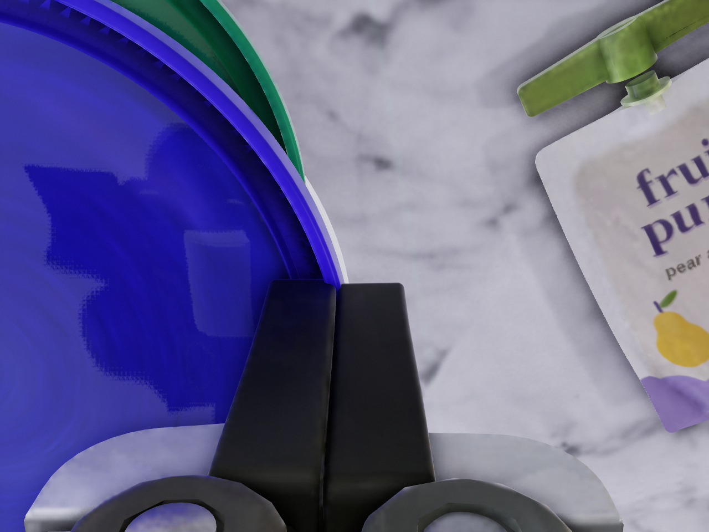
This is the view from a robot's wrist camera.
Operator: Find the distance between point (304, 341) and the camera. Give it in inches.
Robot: 2.5in
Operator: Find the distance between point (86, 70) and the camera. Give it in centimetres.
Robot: 7.3cm
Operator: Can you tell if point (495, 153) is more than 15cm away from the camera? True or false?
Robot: True
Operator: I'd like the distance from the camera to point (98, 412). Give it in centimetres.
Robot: 8.5cm
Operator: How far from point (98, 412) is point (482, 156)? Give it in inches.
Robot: 6.7in
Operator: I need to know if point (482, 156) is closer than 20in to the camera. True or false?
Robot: True
